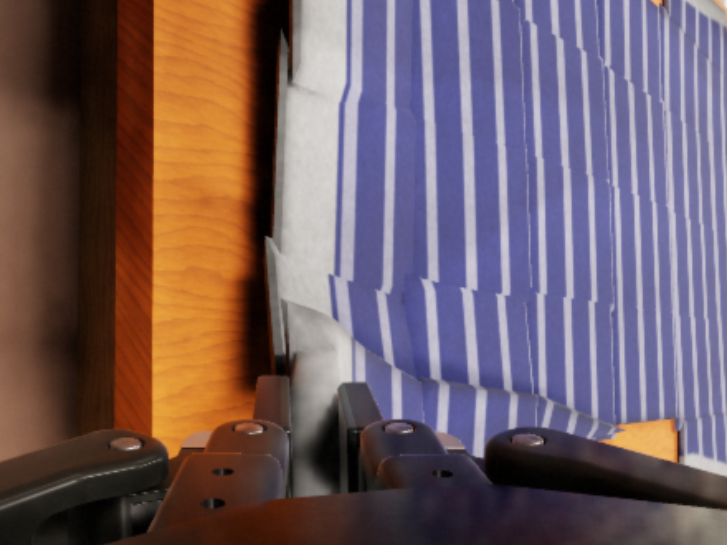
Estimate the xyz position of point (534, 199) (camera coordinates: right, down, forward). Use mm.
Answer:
(77, -34, 339)

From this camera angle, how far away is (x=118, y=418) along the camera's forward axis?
0.195m

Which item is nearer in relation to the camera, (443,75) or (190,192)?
(190,192)

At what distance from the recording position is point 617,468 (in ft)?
0.316

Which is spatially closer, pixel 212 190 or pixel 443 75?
pixel 212 190

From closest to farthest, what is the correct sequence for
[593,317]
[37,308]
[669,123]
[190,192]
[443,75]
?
[190,192], [37,308], [443,75], [593,317], [669,123]

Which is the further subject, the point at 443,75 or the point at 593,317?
the point at 593,317

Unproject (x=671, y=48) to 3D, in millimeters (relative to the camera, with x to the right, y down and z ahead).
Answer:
(197, -145, 490)

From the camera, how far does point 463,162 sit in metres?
0.296

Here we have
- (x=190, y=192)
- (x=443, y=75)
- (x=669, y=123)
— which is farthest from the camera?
(x=669, y=123)

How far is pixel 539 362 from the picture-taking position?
331mm

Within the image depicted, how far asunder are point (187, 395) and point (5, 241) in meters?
0.099

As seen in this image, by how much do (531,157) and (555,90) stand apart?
0.150 ft

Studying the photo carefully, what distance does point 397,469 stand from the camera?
0.084 meters

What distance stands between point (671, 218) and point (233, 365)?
0.353 metres

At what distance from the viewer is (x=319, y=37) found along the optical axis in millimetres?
212

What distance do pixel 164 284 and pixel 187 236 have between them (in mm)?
16

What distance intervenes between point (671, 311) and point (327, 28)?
325 millimetres

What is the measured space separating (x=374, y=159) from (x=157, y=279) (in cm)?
9.1

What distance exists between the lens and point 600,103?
0.400m

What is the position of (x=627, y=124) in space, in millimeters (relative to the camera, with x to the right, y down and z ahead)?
(148, -84, 425)

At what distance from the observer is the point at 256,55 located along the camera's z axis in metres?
0.221

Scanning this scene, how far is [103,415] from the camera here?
239 mm
